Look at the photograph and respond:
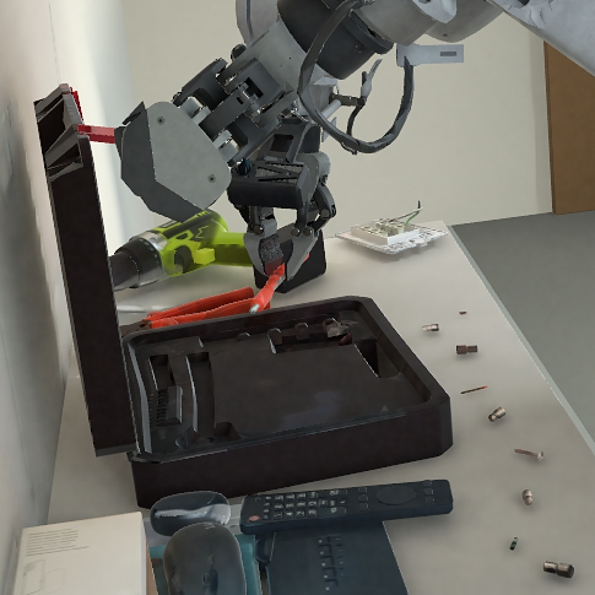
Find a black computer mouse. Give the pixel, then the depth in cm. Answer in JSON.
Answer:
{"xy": [216, 571], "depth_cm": 102.3}

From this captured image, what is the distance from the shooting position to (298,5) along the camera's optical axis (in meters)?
0.777

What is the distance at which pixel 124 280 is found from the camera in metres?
1.664

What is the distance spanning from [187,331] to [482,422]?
1.075 feet

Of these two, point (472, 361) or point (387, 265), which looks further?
point (387, 265)

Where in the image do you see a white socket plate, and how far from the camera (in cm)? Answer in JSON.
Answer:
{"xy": [371, 234], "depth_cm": 175.0}

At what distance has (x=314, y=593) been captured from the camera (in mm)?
1032

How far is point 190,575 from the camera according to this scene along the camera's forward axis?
1021 millimetres

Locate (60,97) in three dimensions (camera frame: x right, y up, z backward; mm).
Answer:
(-210, 178, -1316)

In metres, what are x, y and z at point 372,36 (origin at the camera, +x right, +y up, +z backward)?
(0.039, 0.137, -0.776)

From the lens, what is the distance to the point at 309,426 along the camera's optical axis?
1.207 metres

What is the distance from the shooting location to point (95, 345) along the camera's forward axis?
1139mm

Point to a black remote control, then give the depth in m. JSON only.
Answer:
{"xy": [261, 520], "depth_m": 1.113}

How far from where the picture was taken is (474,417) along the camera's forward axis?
4.239 ft

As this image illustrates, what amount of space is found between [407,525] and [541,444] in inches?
6.51

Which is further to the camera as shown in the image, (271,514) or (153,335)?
(153,335)

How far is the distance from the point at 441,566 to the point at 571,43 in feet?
1.487

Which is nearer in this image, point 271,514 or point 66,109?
point 271,514

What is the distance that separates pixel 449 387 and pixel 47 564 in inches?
19.51

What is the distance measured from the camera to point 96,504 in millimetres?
1215
